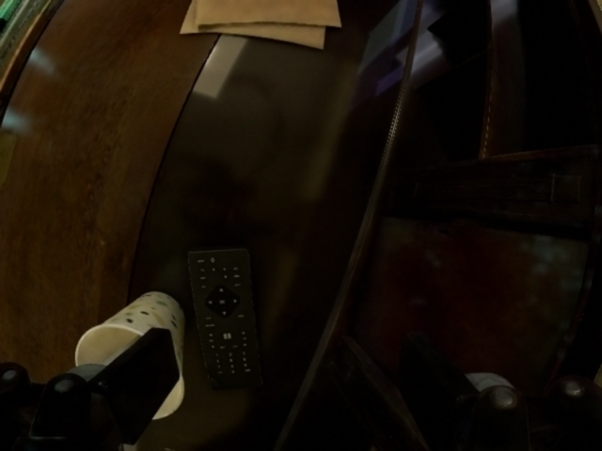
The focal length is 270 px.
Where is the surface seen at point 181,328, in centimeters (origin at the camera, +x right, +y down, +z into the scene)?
(-10.9, 9.4, 21.7)

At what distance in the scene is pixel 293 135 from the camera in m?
0.267

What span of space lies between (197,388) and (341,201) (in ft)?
0.912

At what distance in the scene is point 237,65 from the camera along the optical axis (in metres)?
0.246

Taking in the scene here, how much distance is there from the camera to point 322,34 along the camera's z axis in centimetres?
26.0

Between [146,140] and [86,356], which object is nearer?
[86,356]

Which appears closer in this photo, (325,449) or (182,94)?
(182,94)

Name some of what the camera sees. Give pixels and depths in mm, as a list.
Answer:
- black remote control (229, 316): 241 mm

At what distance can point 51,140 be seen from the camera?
0.220m

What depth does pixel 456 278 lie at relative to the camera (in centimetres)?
16.7

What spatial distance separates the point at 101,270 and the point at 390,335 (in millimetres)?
307

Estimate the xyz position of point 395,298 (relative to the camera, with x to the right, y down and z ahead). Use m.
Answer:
(0.088, 0.068, 0.234)

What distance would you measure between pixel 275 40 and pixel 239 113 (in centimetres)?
9.9

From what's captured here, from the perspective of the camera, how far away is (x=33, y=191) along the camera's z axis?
220 mm

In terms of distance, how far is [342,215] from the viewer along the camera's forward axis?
0.287 metres

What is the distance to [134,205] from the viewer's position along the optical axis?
9.37 inches

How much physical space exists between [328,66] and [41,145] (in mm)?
372

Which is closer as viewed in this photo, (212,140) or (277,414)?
(212,140)
